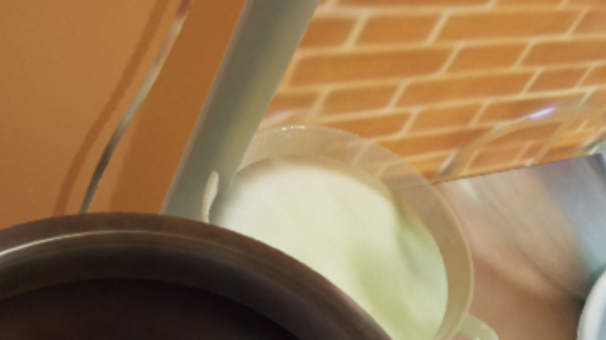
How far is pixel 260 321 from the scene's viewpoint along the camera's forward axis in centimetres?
49.9

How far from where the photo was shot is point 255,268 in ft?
1.59

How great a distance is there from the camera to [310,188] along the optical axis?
2.023 feet

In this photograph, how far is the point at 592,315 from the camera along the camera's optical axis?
2.452ft

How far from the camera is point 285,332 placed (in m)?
0.50

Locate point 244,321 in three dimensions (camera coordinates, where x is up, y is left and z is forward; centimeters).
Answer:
(-8.7, 3.3, 49.6)

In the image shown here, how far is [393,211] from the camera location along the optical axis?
0.63 meters

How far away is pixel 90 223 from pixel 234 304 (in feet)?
0.32

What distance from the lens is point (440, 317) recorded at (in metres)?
0.58

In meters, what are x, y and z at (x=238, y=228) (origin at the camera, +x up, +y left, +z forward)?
(-0.039, 0.042, 0.571)

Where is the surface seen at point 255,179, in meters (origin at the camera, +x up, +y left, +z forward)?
(-0.007, 0.032, 0.604)

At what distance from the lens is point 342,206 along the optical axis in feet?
2.02

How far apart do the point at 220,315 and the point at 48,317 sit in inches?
3.60

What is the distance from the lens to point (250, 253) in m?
0.48
